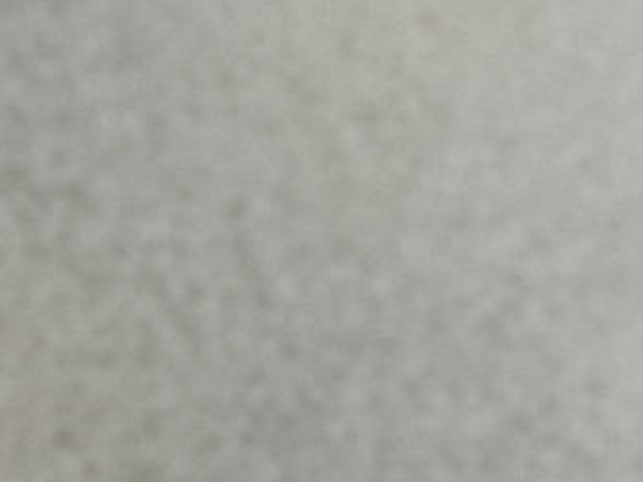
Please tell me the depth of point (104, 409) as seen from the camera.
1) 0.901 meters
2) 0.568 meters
1)
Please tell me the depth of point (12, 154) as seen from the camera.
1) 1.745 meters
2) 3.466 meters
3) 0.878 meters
3)
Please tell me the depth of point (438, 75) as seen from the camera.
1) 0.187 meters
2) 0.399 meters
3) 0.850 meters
3)
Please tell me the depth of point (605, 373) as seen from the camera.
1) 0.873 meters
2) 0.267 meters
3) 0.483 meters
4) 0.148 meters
1)
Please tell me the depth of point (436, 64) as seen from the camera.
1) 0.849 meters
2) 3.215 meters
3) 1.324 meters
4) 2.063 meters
1)
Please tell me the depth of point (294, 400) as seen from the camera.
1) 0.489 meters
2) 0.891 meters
2)
